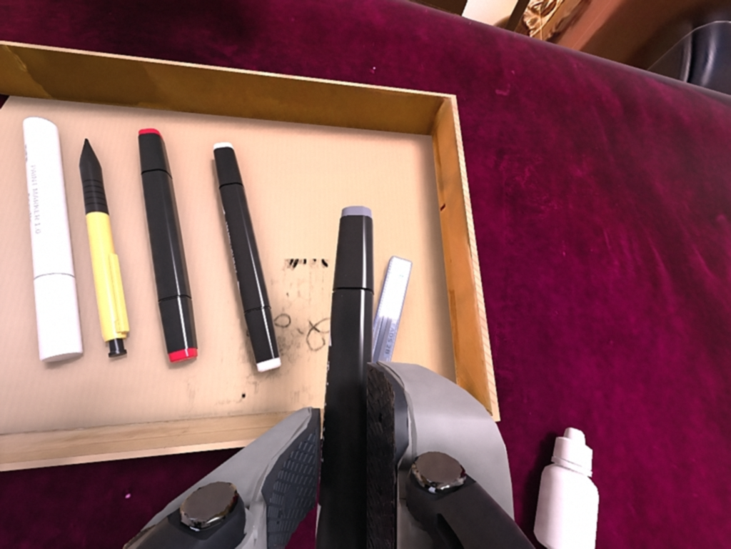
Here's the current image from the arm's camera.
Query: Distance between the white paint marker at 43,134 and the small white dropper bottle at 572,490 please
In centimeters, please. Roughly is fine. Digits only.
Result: 36
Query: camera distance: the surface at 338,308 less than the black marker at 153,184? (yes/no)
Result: Yes
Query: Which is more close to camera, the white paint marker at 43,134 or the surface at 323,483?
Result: surface at 323,483
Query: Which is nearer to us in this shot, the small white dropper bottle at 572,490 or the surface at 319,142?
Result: small white dropper bottle at 572,490
